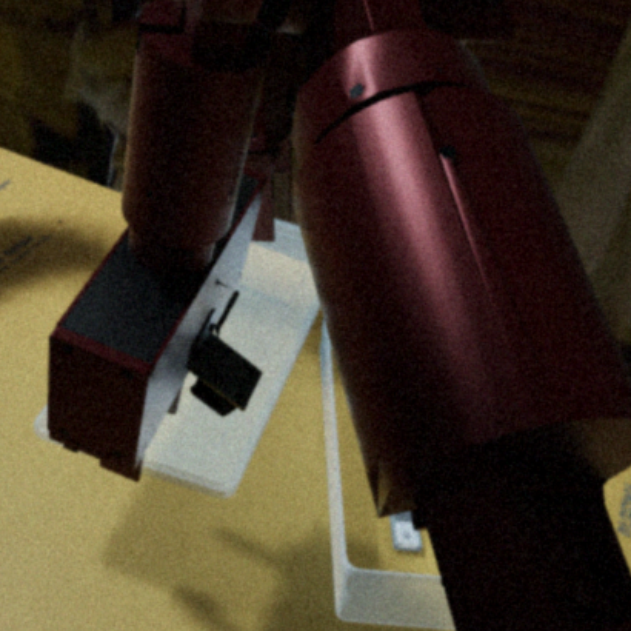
From the clear plastic tray located at (x=377, y=597), how far is the surface at (x=504, y=216)? Use a full sentence.

The straight-line distance between the clear plastic tray located at (x=377, y=597) and the surface at (x=504, y=216) is 353 mm.

Estimate the camera's range to the clear plastic tray located at (x=377, y=597). Use a full sentence.

The photo places the clear plastic tray located at (x=377, y=597) at a depth of 499 mm.

Can you measure the surface at (x=476, y=297) to the surface at (x=584, y=444)? Use a full sentence.

A string stretched from the surface at (x=476, y=297) to the surface at (x=584, y=444) would measure 40 mm.

